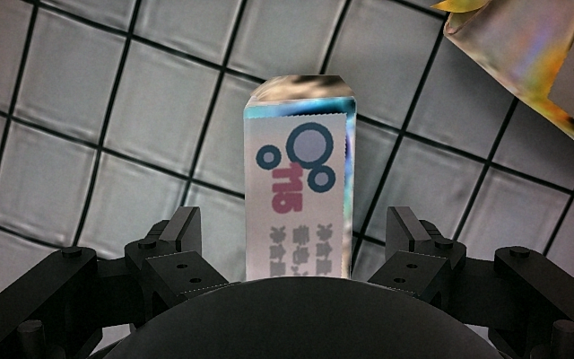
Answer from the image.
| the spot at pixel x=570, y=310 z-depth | 12.7 cm |
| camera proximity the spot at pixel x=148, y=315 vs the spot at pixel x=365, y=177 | the spot at pixel x=148, y=315 |
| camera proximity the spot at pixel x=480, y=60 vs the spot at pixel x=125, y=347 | the spot at pixel x=125, y=347 |
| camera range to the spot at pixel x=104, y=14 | 23.3 cm |
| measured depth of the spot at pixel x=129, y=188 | 25.0 cm |
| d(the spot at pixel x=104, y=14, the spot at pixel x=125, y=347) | 18.3 cm |
